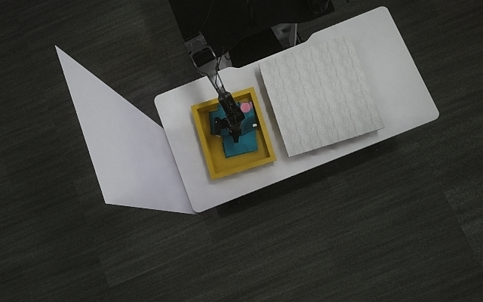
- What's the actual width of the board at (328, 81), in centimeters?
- The breadth of the board at (328, 81) is about 43 cm.
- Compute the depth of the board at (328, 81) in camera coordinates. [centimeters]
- The board at (328, 81) is at a depth of 195 cm.
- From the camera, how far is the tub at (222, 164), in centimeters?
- The distance between the camera and the tub at (222, 164) comes out to 202 cm.
